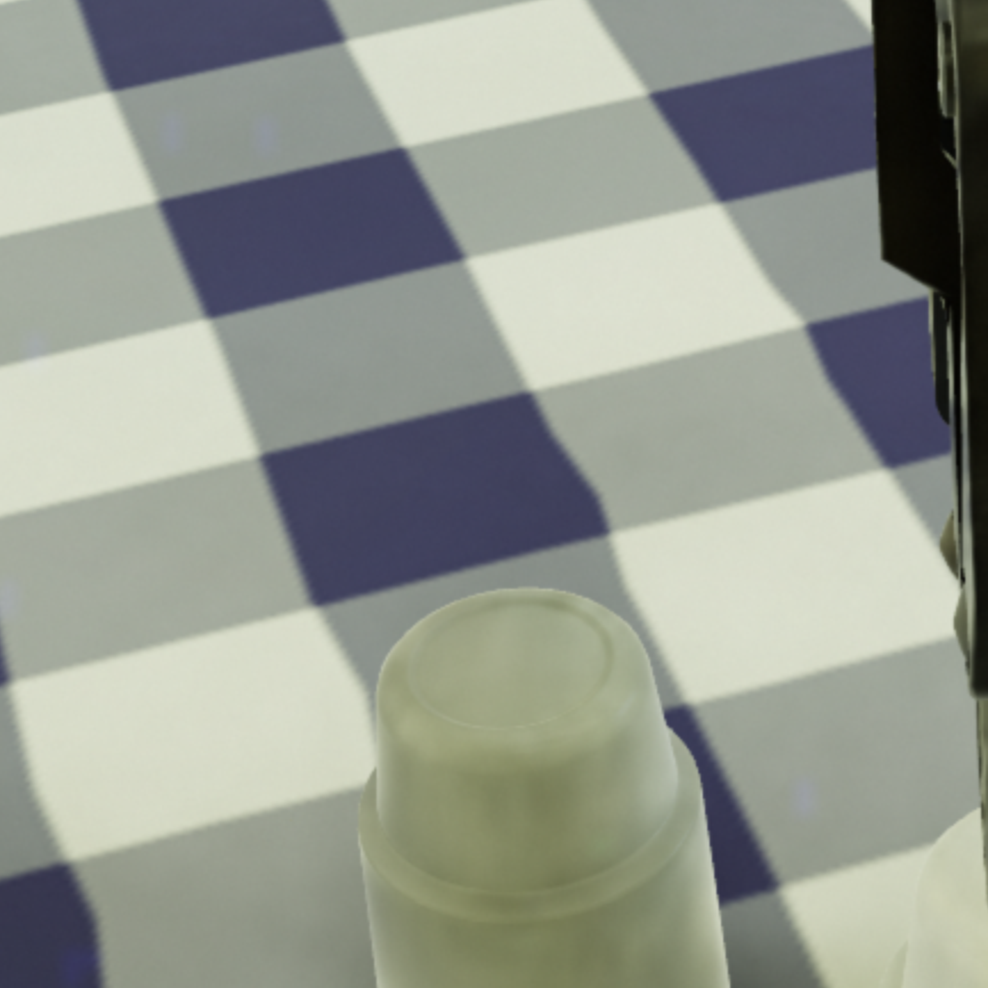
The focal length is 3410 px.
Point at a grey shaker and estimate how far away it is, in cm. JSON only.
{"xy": [507, 927], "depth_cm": 36.4}
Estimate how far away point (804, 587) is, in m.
0.486
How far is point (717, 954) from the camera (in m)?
0.388
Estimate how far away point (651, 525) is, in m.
0.500
